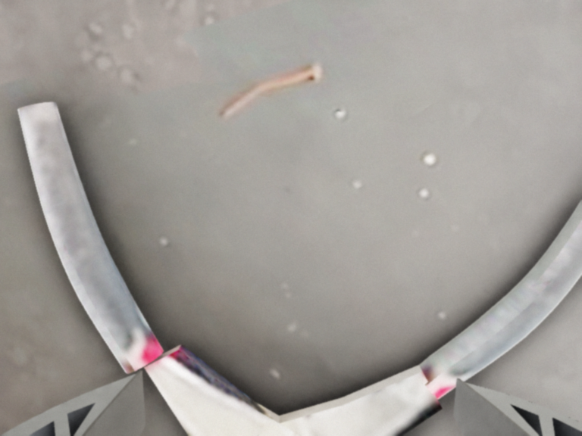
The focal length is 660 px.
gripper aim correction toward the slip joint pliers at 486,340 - right by 5 centimetres and up by 1 centimetre
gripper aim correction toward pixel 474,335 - right by 5 centimetres and up by 1 centimetre
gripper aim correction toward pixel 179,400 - left by 3 centimetres and down by 1 centimetre
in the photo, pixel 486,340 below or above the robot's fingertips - above
